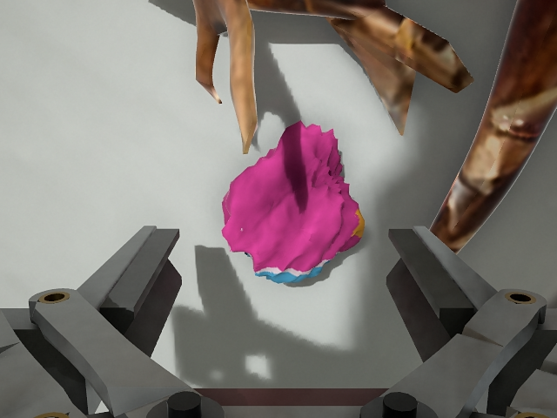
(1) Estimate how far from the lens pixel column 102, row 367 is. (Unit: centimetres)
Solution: Approx. 9.1 centimetres
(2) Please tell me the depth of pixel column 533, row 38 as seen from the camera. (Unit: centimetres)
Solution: Approx. 18.5 centimetres
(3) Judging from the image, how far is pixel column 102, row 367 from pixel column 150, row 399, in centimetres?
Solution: Approx. 1.1 centimetres
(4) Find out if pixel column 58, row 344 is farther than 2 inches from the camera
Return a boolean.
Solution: True
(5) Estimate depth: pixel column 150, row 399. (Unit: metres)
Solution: Approx. 0.085 metres
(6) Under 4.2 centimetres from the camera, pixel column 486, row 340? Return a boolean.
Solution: False
